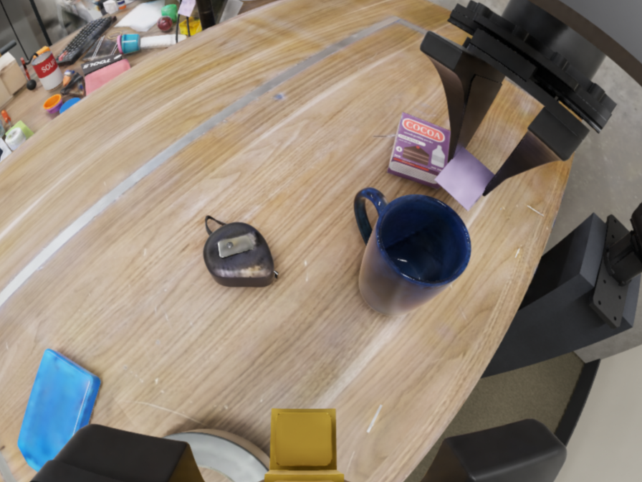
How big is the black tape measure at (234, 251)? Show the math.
Physical size ≈ 6.7 cm
Edges: (203, 250), (271, 254)
Apparent size = sqrt((271 - 203)^2 + (254 - 250)^2) = 68 px
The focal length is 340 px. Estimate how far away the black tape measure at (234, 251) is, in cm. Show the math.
Depth = focal length * physical size / apparent size = 340 * 6.7 / 68 = 33.5 cm
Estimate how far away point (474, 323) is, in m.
0.318
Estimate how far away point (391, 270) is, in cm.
23.9
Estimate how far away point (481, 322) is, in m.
0.318
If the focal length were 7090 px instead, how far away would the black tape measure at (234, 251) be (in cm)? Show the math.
Depth = focal length * physical size / apparent size = 7090 * 6.7 / 68 = 698.6 cm
